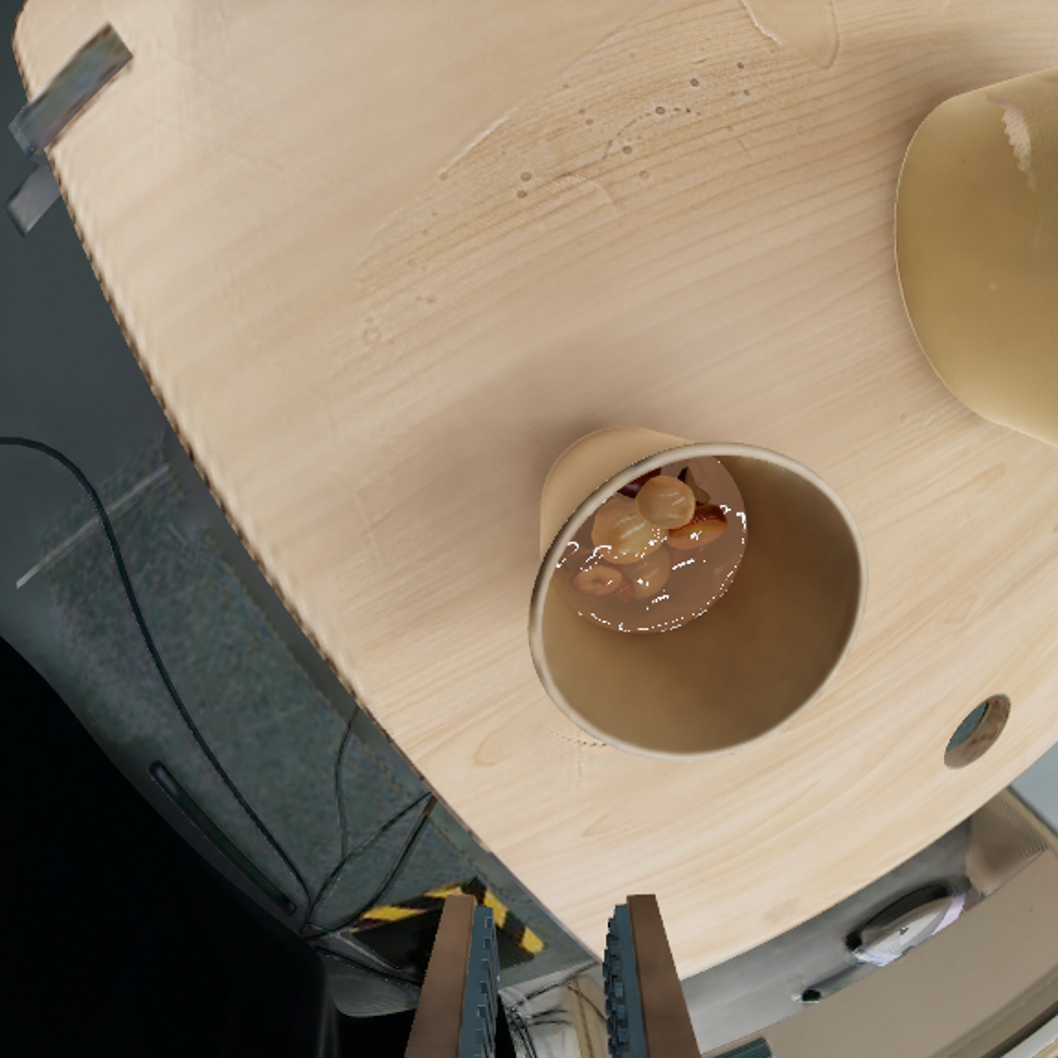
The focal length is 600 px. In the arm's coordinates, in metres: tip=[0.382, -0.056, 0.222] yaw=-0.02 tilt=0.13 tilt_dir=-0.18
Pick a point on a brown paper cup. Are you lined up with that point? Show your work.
Brown paper cup: at (647, 627)
Where the gripper would land: (501, 628)
Error right in the picture ≈ 0.041 m
Error up in the picture ≈ 0.016 m
Picture right, in the arm's axes = (cos(yaw), sin(yaw)) = (cos(-0.02), sin(-0.02)) = (1.000, -0.020)
Picture up, in the arm's axes = (-sin(yaw), cos(yaw)) = (0.020, 1.000)
Move = error right × picture right + error up × picture up = 0.041 × (1.000, -0.020) + 0.016 × (0.020, 1.000) = (0.041, 0.015) m
Goal = tip + move = (0.382, -0.056) + (0.041, 0.015) = (0.423, -0.041) m
Distance to move = √(0.041² + 0.015²) = 0.044 m
Lined up (within 0.02 m)? 0.044 ≥ 0.02, so no
